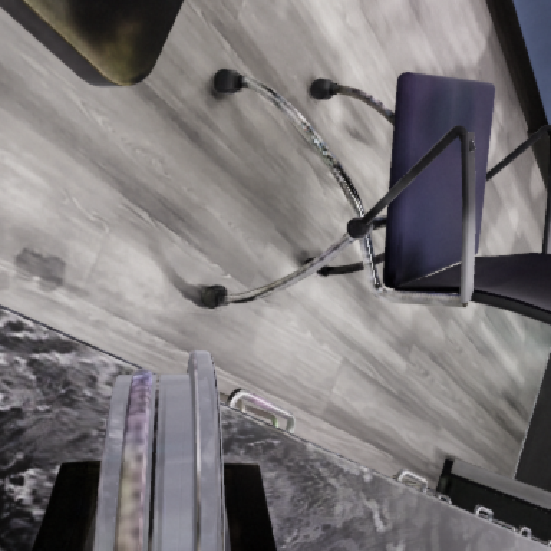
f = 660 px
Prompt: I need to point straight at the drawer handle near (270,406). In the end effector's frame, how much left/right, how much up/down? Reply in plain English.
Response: The sideways and vertical offset from the gripper's axis to the drawer handle near (270,406) is 76 mm to the right and 170 mm down.

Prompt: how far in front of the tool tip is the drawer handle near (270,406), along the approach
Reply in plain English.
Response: Along where the gripper points, the separation between its tips and the drawer handle near (270,406) is 400 mm.

